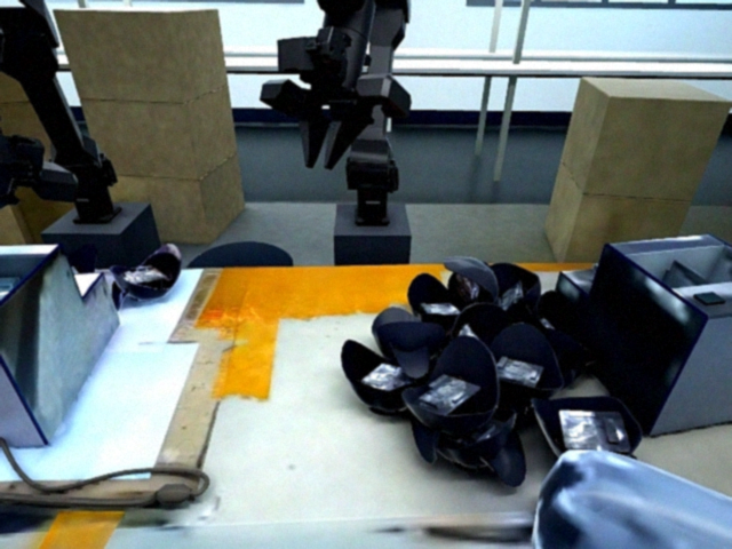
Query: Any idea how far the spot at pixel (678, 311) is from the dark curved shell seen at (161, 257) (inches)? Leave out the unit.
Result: 24.8
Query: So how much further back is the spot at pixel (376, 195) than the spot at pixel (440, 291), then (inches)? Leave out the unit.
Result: 8.3
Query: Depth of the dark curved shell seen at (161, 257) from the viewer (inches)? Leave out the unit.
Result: 26.1
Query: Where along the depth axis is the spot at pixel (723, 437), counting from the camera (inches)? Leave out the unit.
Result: 17.8
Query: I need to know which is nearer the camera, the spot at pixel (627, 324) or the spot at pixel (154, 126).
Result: spot at pixel (627, 324)
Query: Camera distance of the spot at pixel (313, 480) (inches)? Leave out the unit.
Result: 16.0
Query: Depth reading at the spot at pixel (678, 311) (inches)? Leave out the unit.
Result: 15.6
